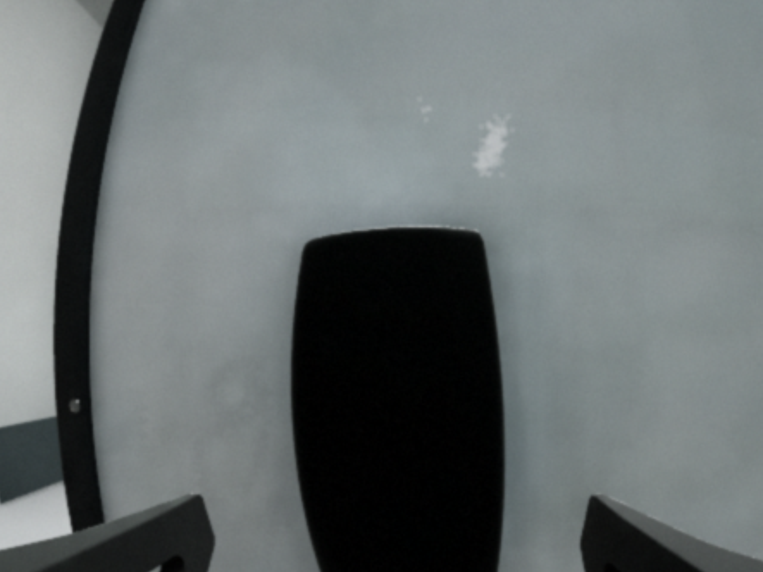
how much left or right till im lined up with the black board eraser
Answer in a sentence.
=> It comes to 0.7 centimeters to the left.
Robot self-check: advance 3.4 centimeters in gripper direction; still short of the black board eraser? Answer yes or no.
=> no
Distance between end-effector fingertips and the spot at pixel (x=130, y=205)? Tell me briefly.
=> About 15.4 centimeters.
